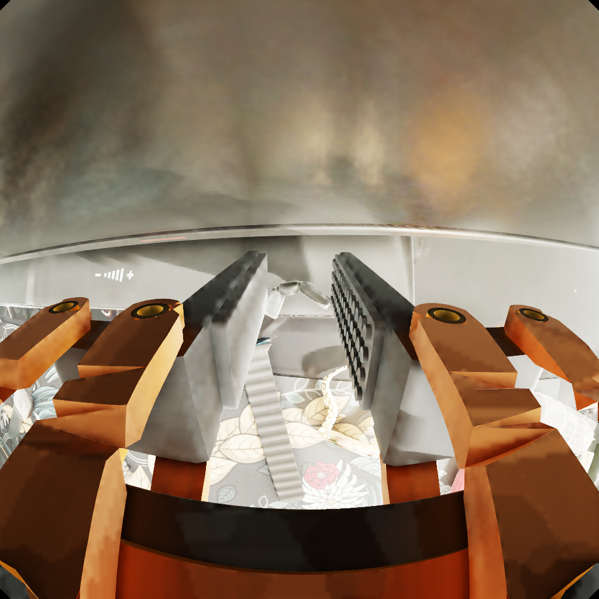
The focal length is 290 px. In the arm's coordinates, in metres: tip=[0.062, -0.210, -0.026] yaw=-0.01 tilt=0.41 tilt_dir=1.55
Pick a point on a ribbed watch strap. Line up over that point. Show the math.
Ribbed watch strap: pixel (269, 412)
Going straight down, the gripper lands at: (299, 286)
Offset right in the image ~ -0.019 m
Offset up in the image ~ -0.083 m
Image right, in the arm's axes = (cos(yaw), sin(yaw)) = (cos(-0.01), sin(-0.01)) = (1.000, -0.010)
Image up, in the arm's axes = (-sin(yaw), cos(yaw)) = (0.010, 1.000)
Move = offset right * image right + offset up * image up = -0.019 * (1.000, -0.010) + (-0.083) * (0.010, 1.000) = (-0.020, -0.083) m
Target = tip + move = (0.062, -0.210) + (-0.020, -0.083) = (0.042, -0.293) m
Distance to move = sqrt((-0.020)**2 + (-0.083)**2) = 0.085 m
Lined up before moving (within 0.02 m)? 0.085 >= 0.02, so no
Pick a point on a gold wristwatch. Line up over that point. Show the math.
Gold wristwatch: pixel (371, 450)
Going straight down, the gripper lands at: (299, 286)
Offset right in the image ~ 0.048 m
Offset up in the image ~ -0.100 m
Image right, in the arm's axes = (cos(yaw), sin(yaw)) = (cos(-0.01), sin(-0.01)) = (1.000, -0.010)
Image up, in the arm's axes = (-sin(yaw), cos(yaw)) = (0.010, 1.000)
Move = offset right * image right + offset up * image up = 0.048 * (1.000, -0.010) + (-0.100) * (0.010, 1.000) = (0.047, -0.100) m
Target = tip + move = (0.062, -0.210) + (0.047, -0.100) = (0.109, -0.310) m
Distance to move = sqrt(0.047**2 + (-0.100)**2) = 0.110 m
Lined up before moving (within 0.02 m)? 0.110 >= 0.02, so no
